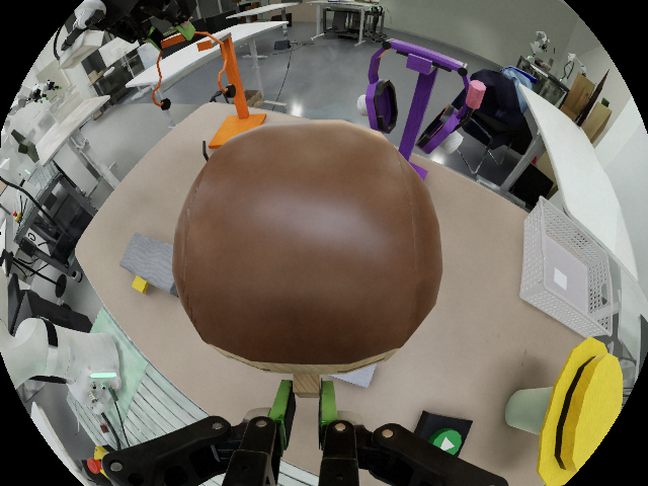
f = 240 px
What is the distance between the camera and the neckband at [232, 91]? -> Approximately 295 millimetres.
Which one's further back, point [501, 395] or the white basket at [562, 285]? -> The white basket at [562, 285].
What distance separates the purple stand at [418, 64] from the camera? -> Approximately 195 millimetres.
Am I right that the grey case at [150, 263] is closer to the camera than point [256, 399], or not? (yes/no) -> No.
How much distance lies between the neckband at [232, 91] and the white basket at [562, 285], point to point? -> Approximately 731 millimetres.
